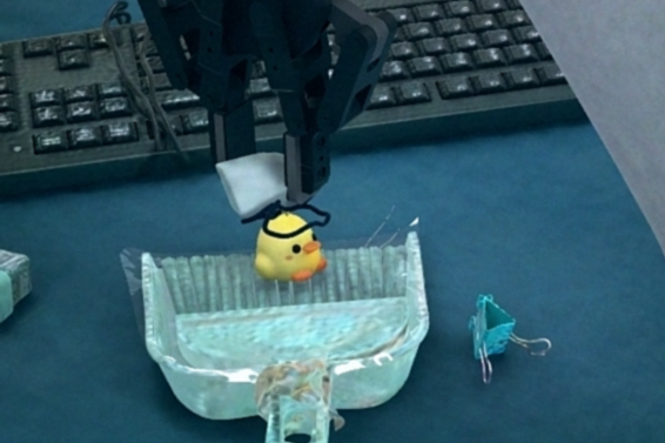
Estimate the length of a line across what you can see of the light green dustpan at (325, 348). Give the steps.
Physical size ~ 12.9 cm
Endpoints: (159, 368), (425, 336)
Size in the image = sqrt((425 - 159)**2 + (368 - 336)**2) = 268 px
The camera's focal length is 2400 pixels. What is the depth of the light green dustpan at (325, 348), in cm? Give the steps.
Distance from the camera = focal length * physical size / size in the image = 2400 * 12.9 / 268 = 115.5 cm
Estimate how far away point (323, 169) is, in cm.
112.3
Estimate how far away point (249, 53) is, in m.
1.098
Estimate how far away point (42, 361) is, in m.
1.206
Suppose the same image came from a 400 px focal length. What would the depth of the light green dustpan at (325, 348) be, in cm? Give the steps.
Distance from the camera = focal length * physical size / size in the image = 400 * 12.9 / 268 = 19.3 cm
